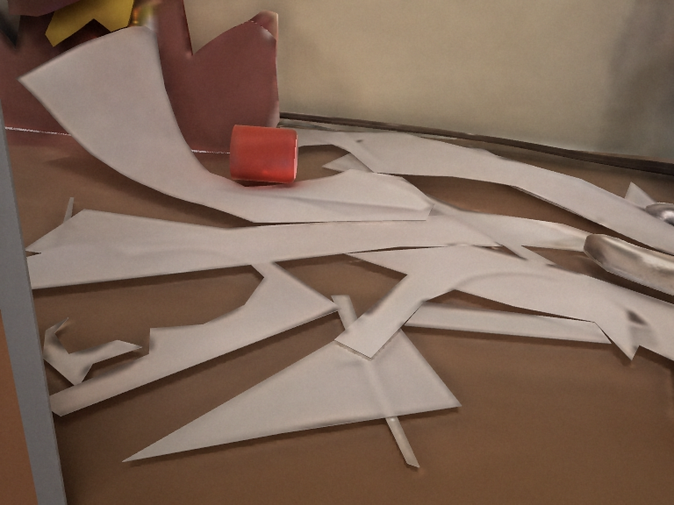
Q1. What's the z-distance of the paper offcuts at [566, 290] from the camera in mm?
A1. 171 millimetres.

Q2. Distance from camera: which is greater, the silver pliers at [662, 279] or the red glue cap at [270, 149]?
A2. The red glue cap.

Q3. Work out how far the spot at [373, 401] is from the camera's viewpoint. Use mm.
A3. 126 millimetres.

Q4. Compute the depth of the spot at [218, 366] in camera coordinates. Use mm.
A4. 136 millimetres.

